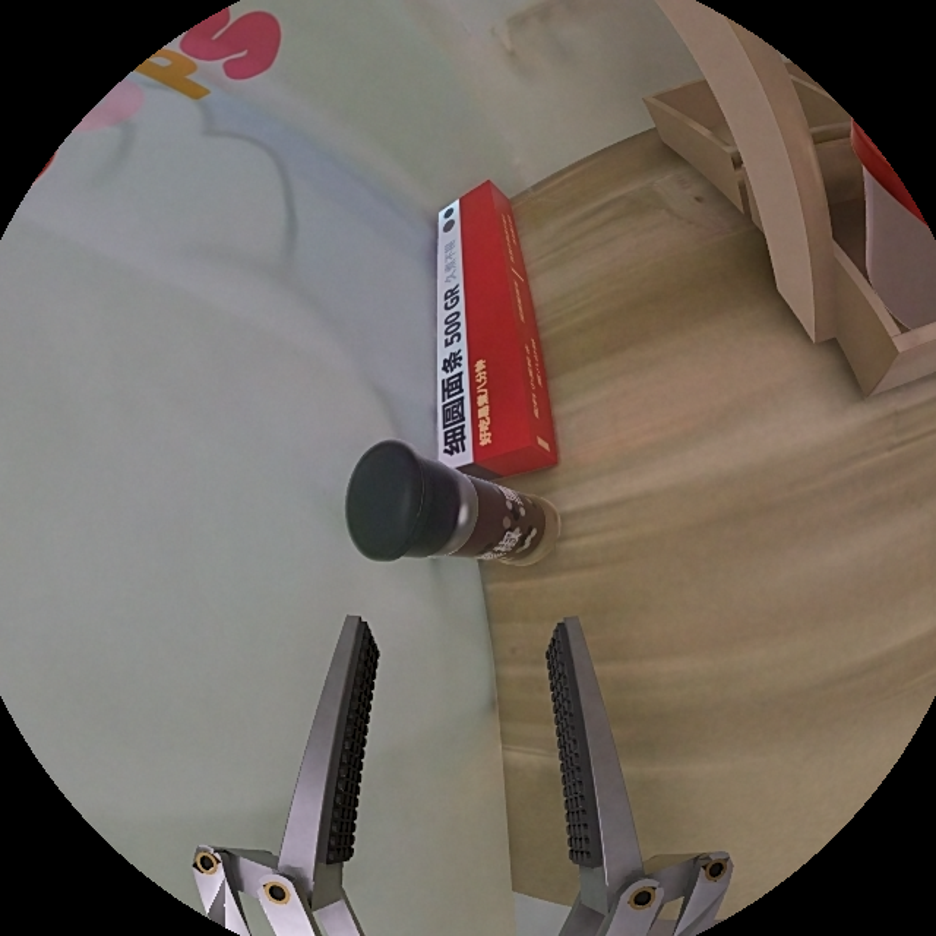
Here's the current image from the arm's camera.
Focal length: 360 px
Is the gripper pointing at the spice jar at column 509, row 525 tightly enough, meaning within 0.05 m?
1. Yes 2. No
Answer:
1
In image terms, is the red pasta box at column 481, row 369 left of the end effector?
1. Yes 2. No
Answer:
2
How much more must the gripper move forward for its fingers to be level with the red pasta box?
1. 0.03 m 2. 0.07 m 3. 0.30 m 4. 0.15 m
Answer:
4
